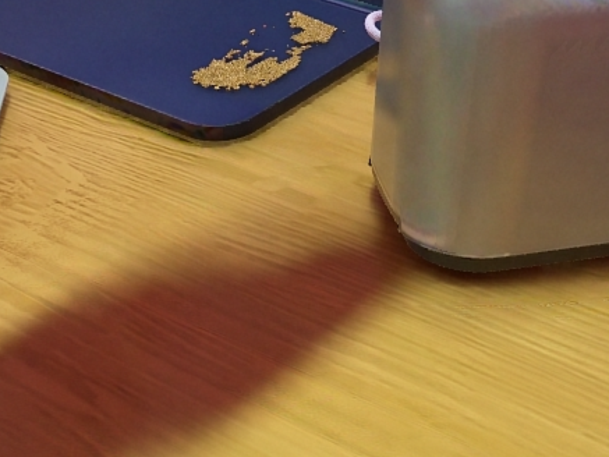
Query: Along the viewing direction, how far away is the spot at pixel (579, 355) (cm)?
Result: 72.8 centimetres.
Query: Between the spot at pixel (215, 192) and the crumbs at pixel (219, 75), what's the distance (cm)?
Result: 13.5 centimetres.
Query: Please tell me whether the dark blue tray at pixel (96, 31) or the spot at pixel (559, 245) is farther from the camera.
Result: The dark blue tray at pixel (96, 31).
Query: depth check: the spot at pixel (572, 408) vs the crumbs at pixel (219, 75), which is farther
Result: The crumbs at pixel (219, 75).
